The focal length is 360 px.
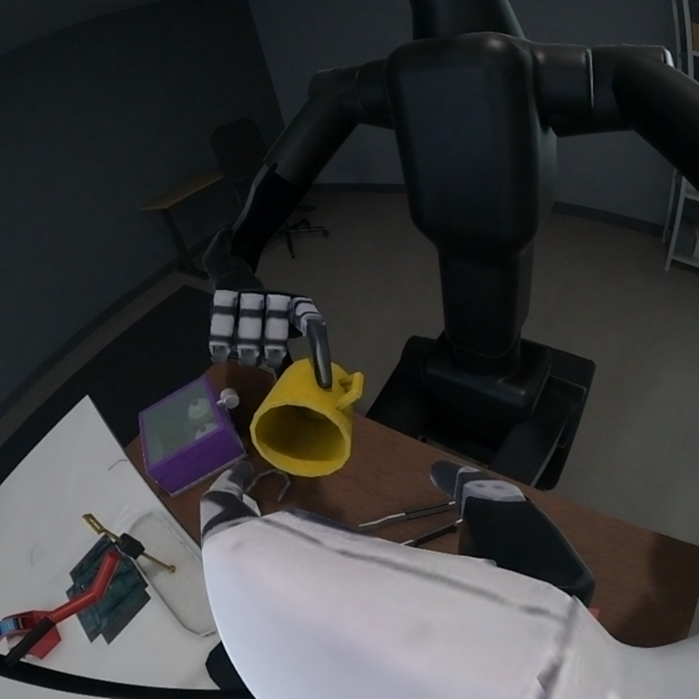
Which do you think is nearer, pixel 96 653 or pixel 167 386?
pixel 96 653

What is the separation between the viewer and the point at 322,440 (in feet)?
0.816

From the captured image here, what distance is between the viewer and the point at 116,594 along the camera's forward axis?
1.114 ft

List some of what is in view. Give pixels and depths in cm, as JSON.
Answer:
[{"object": "yellow cup", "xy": [305, 421], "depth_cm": 26.4}, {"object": "long platter", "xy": [157, 541], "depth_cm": 39.6}, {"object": "cake box", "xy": [181, 449], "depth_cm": 42.8}]

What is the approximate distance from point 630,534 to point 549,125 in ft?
1.516

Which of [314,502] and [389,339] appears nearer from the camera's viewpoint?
[314,502]

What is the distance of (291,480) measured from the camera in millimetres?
442

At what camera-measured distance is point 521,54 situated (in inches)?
9.56

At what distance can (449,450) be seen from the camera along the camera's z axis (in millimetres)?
1231

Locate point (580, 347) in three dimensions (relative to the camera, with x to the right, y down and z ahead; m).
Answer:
(1.042, -0.010, 1.417)

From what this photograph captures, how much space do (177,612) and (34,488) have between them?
1.563ft

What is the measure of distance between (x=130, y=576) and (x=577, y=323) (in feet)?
6.148

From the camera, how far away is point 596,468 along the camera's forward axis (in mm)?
1006

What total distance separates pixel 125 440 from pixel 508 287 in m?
1.879

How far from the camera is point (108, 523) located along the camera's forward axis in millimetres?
429

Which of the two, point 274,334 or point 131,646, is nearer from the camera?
point 274,334

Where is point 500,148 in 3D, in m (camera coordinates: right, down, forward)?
(0.154, -0.205, 0.311)

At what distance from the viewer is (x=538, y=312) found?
1.647m
